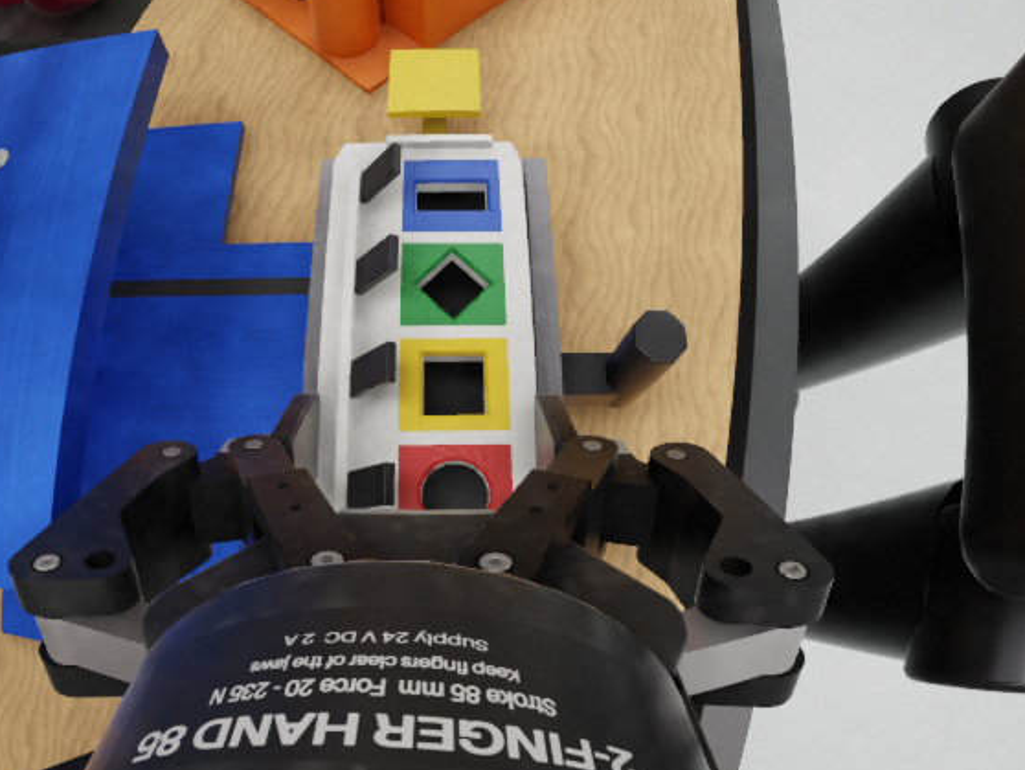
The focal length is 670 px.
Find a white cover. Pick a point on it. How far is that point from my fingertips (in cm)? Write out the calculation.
Where the fingertips would meet: pixel (427, 418), depth: about 19.8 cm
White cover: pixel (390, 471), depth: about 16.3 cm
Forward = object depth - fingertip depth = 16.3 - 19.8 = -3.5 cm
Right of the fingertips: about -0.8 cm
Down from the fingertips: about 0.8 cm
Straight-line distance = sqrt(forward^2 + right^2 + down^2) = sqrt((-3.5)^2 + (-0.8)^2 + 0.8^2) = 3.7 cm
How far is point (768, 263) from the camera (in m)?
0.312
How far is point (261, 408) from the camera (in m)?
0.258
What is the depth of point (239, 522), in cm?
14.4
